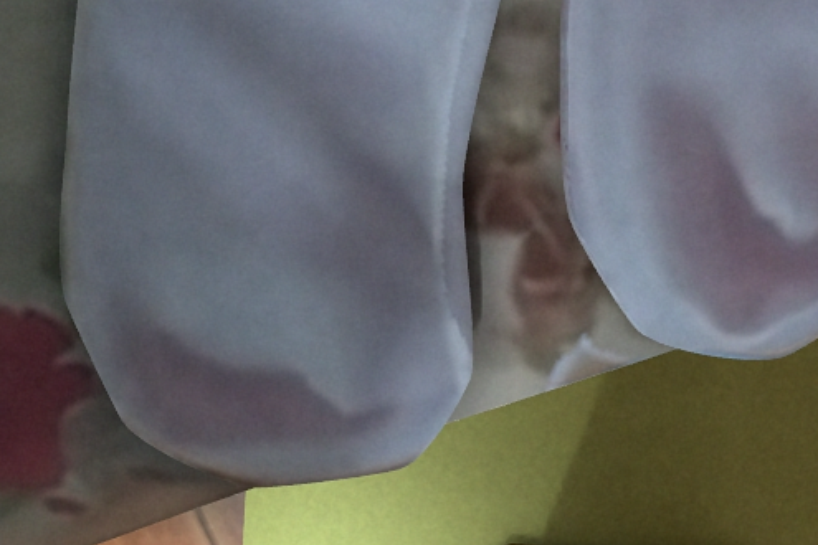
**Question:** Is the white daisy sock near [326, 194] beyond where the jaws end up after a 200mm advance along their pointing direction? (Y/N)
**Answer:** N

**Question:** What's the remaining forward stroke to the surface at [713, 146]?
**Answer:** 12cm

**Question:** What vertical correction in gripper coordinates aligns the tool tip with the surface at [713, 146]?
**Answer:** Down: 2cm

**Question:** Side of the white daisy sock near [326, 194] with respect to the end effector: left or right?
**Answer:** Left

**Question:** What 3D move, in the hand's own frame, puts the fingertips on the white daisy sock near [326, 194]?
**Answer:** Left: 3cm, then down: 3cm, then forward: 12cm

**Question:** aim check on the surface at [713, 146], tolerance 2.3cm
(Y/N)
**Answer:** N

